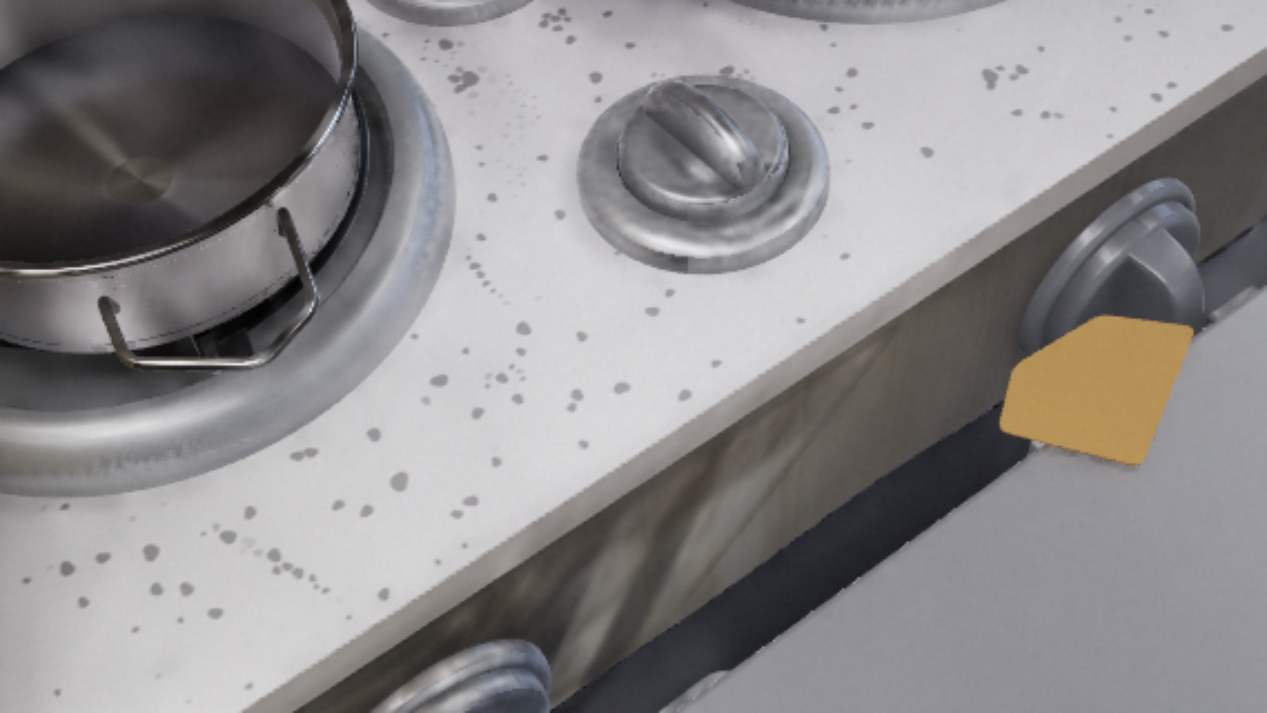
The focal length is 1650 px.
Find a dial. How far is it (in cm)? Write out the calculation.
Location: (718, 139)
Edges: (619, 150), (787, 150)
Span in pixels = 787 − 619 = 168 px
Real span ≈ 3.5 cm
Distance = focal length × real span / span in pixels = 1650 × 3.5 / 168 = 34.4 cm
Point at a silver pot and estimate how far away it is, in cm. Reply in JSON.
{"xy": [25, 110], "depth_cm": 34.1}
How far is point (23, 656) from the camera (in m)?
0.292
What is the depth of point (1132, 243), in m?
0.382
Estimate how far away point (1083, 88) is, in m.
0.363
